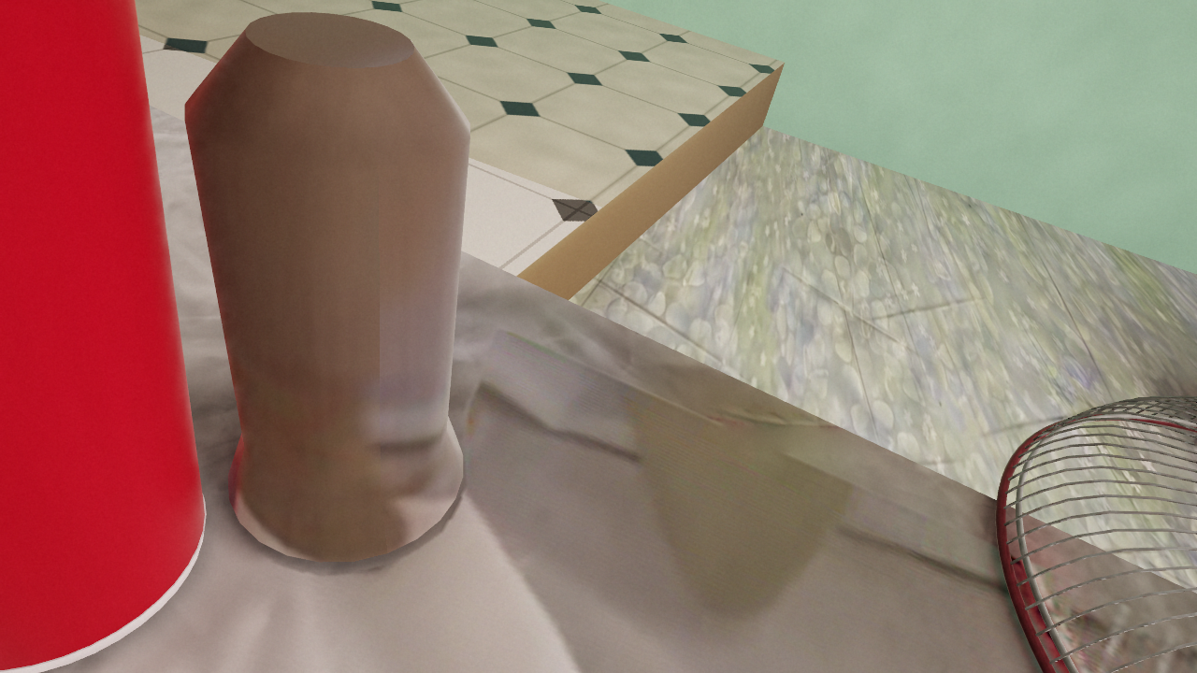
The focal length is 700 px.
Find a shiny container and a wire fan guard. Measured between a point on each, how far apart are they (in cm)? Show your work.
Shiny container: pixel (357, 331), depth ≈ 19.3 cm
Wire fan guard: pixel (1038, 651), depth ≈ 27.2 cm
Offset in the image plane ≈ 26.8 cm
Depth offset = 27.2 − 19.3 = 7.9 cm
Total distance = √(offset in the image plane² + depth offset²) = √(26.8² + 7.9²) = 27.9 cm
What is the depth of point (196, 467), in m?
0.230
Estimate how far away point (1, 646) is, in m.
0.191
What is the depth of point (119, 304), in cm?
15.9
